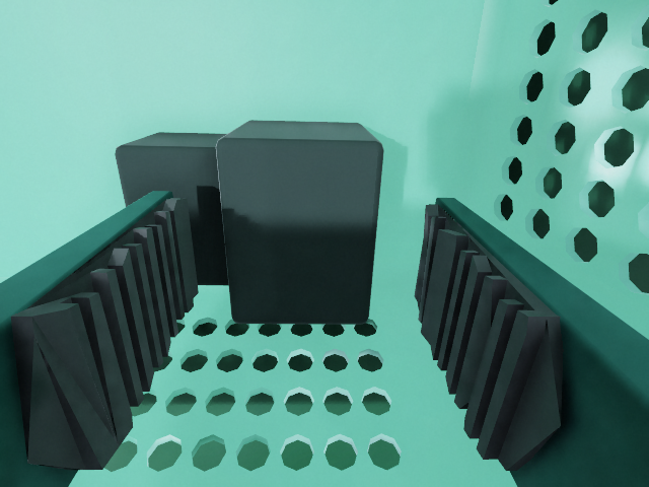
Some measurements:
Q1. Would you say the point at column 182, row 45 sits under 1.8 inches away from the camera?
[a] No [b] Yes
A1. [a]

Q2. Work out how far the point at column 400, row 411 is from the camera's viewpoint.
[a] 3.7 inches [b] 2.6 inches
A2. [a]

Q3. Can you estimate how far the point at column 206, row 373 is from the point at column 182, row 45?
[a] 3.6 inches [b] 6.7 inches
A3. [a]

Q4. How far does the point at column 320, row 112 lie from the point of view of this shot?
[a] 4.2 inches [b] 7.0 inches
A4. [a]

